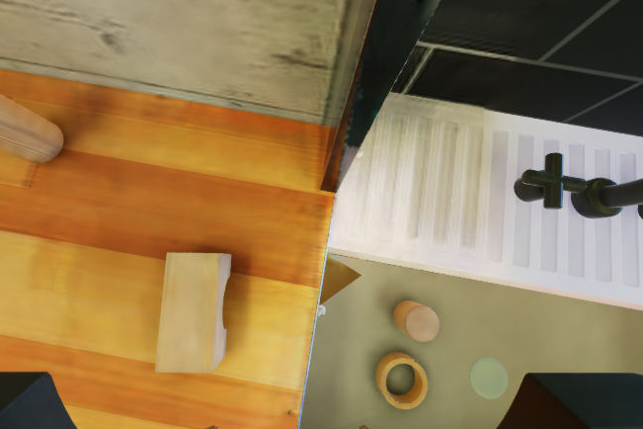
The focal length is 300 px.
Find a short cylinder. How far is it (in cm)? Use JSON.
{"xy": [423, 321], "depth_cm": 24.5}
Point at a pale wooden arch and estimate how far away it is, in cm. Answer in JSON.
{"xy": [181, 327], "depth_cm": 15.5}
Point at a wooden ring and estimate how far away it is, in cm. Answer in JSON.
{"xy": [418, 393], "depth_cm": 25.1}
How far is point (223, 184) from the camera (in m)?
0.200
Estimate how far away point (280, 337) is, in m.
0.183
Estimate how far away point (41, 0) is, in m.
0.138
